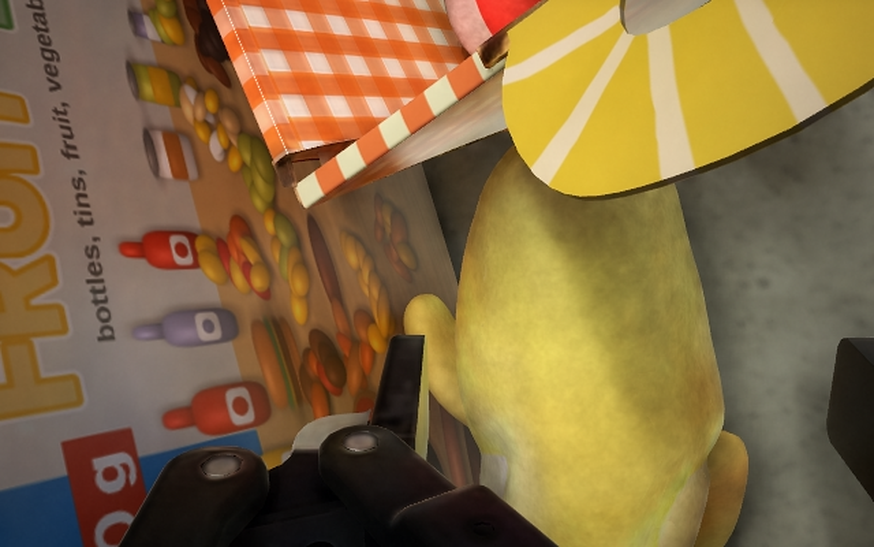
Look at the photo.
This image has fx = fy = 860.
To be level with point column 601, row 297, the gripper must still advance 11mm.
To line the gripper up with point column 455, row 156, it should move 35mm left and 20mm up.
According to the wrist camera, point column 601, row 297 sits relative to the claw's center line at 9mm up.
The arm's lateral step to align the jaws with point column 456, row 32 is 34mm left.
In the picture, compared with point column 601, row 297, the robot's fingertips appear lower.
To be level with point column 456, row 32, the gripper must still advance 53mm.
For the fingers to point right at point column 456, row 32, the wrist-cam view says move up.
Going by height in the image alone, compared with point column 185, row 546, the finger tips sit higher.
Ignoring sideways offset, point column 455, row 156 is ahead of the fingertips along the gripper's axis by 96mm.
